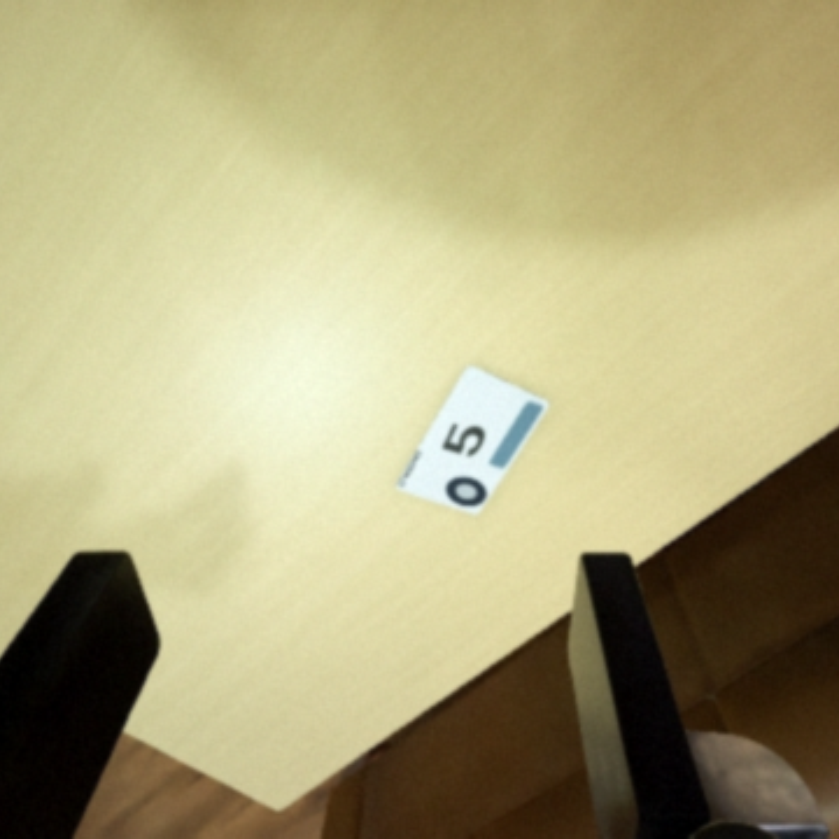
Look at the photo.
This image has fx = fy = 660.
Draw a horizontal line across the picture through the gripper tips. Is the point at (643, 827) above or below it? below
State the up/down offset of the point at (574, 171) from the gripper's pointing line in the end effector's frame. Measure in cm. up 1.8 cm
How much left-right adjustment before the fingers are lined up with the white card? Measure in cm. right 2.8 cm
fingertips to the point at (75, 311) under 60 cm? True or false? true
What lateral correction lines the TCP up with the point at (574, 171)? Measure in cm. right 6.7 cm
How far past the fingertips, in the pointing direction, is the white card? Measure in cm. around 21.7 cm
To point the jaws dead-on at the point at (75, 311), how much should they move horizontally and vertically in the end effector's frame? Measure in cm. left 17.0 cm and down 4.7 cm
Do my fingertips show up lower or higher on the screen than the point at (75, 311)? lower
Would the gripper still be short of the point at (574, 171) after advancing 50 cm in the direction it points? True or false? false
